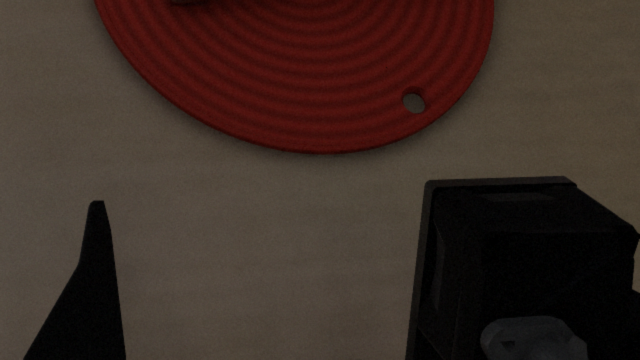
point [583, 313] camera depth (mm) = 156
larger camera distance point [279, 44] or point [577, 318] = point [279, 44]
measured depth of point [194, 70] (mm) = 426
sensor-to-point [540, 184] distance (mm) = 170
